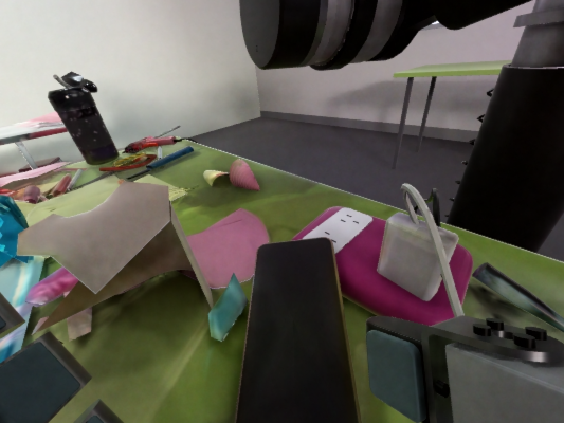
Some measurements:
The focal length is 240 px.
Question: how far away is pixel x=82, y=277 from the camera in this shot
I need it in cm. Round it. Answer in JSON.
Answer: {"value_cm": 11}

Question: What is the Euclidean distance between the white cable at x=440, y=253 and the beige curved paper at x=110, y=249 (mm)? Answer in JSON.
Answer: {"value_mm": 176}

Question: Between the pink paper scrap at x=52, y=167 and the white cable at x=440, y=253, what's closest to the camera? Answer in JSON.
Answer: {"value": "white cable"}

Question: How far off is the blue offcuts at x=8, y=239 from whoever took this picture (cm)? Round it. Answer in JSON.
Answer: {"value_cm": 29}

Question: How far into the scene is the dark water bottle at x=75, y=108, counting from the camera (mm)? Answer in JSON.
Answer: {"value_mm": 527}

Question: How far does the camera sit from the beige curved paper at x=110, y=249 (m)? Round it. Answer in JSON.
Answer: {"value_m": 0.13}

